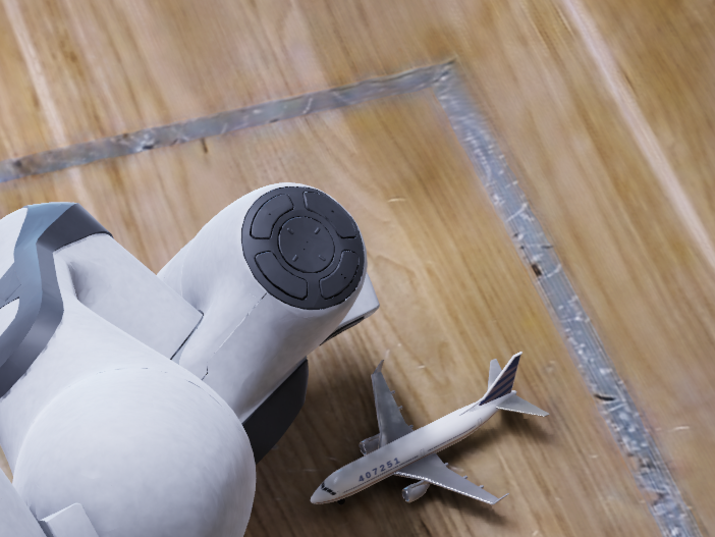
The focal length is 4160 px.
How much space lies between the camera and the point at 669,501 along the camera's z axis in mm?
2351

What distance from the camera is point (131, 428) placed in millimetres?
1823

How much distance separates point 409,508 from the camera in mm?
2352

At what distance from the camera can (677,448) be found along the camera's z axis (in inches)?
93.70

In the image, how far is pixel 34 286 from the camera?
2.019m

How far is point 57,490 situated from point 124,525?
34 mm

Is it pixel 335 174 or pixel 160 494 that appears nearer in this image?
pixel 160 494

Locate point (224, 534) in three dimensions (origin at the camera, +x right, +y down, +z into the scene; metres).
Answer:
(-0.059, 0.117, 1.837)

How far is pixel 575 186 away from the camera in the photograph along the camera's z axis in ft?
8.325

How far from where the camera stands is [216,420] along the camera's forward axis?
1881 mm

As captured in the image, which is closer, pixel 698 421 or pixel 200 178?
pixel 698 421

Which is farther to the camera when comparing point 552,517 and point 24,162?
point 24,162

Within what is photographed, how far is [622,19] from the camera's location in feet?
8.683

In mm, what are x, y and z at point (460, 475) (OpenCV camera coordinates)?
(59, 118, 2370)

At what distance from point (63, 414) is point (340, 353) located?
596 millimetres

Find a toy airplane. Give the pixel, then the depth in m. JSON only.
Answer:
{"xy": [408, 460], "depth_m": 2.355}

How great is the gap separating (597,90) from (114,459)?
849 mm

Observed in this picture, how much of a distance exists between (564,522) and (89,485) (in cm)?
58.1
